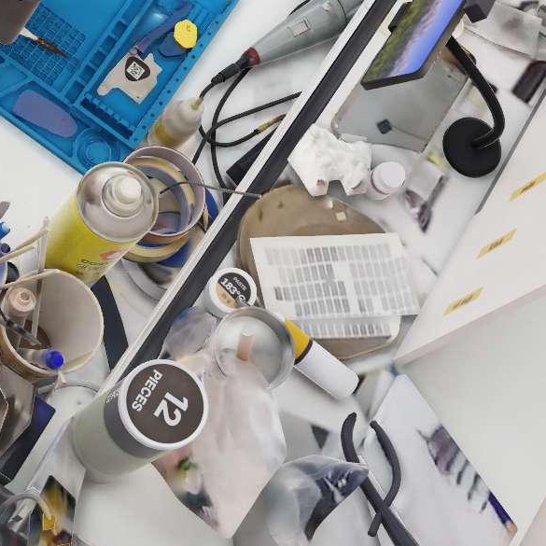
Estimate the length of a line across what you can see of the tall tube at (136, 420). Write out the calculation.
Real size ≈ 6.4 cm
Opposite edges: (117, 383), (157, 459)
Size in the image = √((157 - 117)² + (459 - 383)²) = 86 px
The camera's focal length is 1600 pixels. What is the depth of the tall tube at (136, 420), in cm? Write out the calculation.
Distance = focal length · real size / size in the image = 1600 · 6.4 / 86 = 119.1 cm
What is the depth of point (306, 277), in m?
1.351
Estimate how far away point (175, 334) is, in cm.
129.8
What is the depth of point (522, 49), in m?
1.474
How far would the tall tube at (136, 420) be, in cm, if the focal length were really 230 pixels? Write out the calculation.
Distance = focal length · real size / size in the image = 230 · 6.4 / 86 = 17.1 cm
